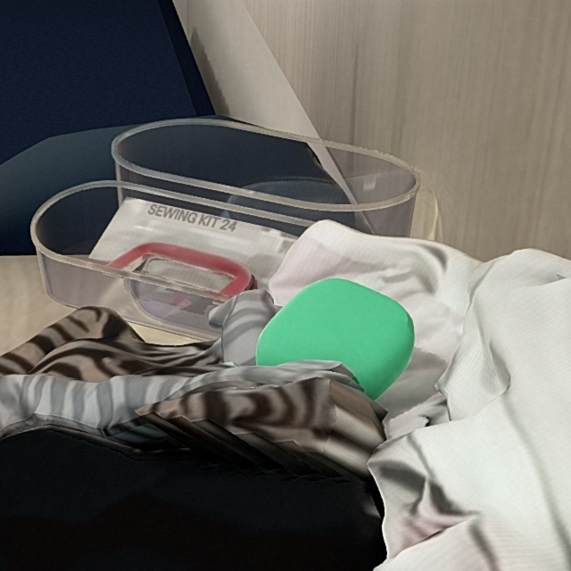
straight-line distance the spot at (35, 155) to the tiger striped garment at (326, 425): 52.5cm
sensor-to-tiger striped garment at (326, 425) distance: 32.9cm
real distance the spot at (214, 344) to the spot at (37, 108): 81.1cm
distance the spot at (77, 61) to the spot at (35, 12): 21.1cm
